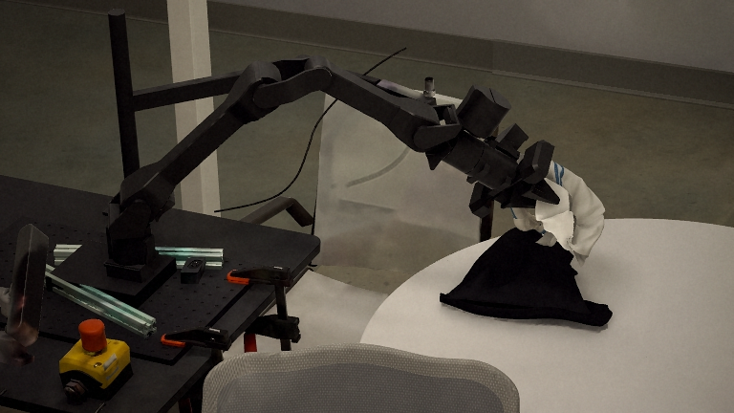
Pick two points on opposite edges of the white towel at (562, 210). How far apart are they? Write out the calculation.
Actual span ~ 12.3 cm
Opposite edges: (541, 244), (582, 180)
Apparent span = sqrt((582 - 541)**2 + (244 - 180)**2) = 76 px
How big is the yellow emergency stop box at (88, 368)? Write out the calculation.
Actual span ~ 10.9 cm
Opposite edges: (65, 394), (115, 340)
Apparent span = sqrt((115 - 65)**2 + (394 - 340)**2) = 74 px
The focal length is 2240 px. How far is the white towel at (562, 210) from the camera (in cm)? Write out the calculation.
Depth = focal length * actual span / apparent span = 2240 * 12.3 / 76 = 362.5 cm
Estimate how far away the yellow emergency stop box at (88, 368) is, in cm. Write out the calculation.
Depth = focal length * actual span / apparent span = 2240 * 10.9 / 74 = 329.9 cm
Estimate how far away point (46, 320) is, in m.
3.387
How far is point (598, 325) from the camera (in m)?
3.517
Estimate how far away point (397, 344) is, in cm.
351.6
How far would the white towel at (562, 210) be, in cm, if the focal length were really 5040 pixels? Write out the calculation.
Depth = focal length * actual span / apparent span = 5040 * 12.3 / 76 = 815.7 cm
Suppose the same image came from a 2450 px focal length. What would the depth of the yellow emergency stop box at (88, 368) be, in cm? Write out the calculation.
Depth = focal length * actual span / apparent span = 2450 * 10.9 / 74 = 360.9 cm
